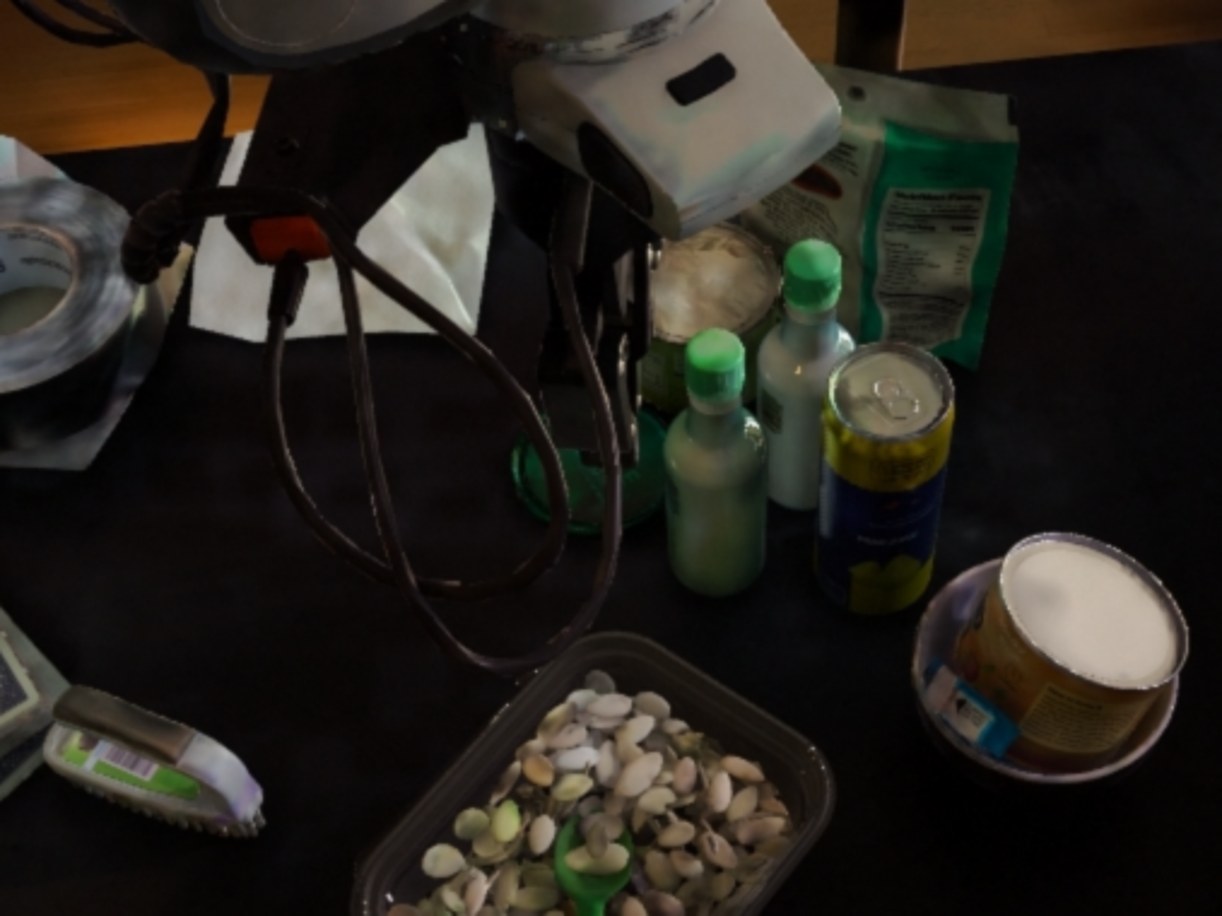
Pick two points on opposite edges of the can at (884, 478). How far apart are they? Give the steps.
Real size ≈ 5.7 cm
Edges: (817, 473), (944, 483)
Apparent size = sqrt((944 - 817)^2 + (483 - 473)^2) = 127 px
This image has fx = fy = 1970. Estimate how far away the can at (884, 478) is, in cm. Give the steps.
Distance = focal length * real size / apparent size = 1970 * 5.7 / 127 = 88.4 cm
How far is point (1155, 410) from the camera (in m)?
1.020
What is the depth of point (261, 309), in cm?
108.3
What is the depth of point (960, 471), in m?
1.003
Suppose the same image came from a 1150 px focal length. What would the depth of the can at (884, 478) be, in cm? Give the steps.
Distance = focal length * real size / apparent size = 1150 * 5.7 / 127 = 51.6 cm
